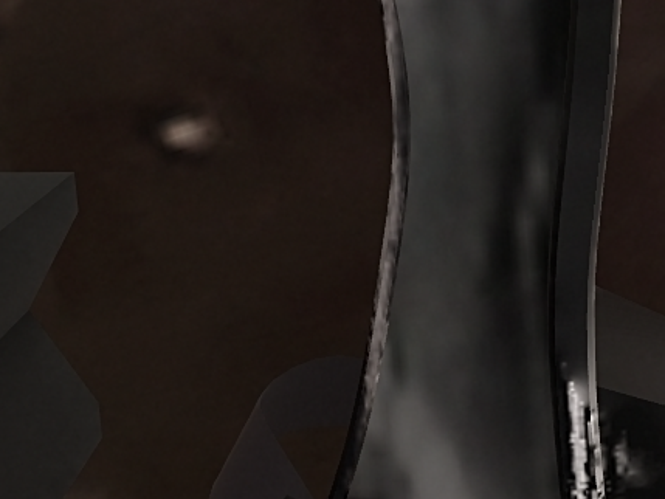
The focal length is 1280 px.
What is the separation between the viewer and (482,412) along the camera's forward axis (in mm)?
150

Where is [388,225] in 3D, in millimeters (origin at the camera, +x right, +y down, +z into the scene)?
(7, -3, 148)

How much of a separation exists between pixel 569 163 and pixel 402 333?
0.092ft

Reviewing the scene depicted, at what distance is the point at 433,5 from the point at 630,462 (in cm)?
6.0

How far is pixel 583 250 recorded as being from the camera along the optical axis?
0.475 feet

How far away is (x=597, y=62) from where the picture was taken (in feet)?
0.447

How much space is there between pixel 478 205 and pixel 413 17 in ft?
0.072

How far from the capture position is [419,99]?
0.470 feet

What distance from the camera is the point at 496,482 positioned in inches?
5.96

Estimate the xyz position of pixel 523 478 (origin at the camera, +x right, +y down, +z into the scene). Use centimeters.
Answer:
(2.3, 2.7, 15.2)

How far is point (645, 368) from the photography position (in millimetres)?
166

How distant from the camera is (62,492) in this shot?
93 millimetres

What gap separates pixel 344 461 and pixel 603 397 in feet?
0.105

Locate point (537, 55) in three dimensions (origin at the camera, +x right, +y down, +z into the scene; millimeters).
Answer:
(22, -21, 137)

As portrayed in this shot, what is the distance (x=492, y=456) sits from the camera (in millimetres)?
151

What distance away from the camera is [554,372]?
0.150m

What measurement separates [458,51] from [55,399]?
63 mm
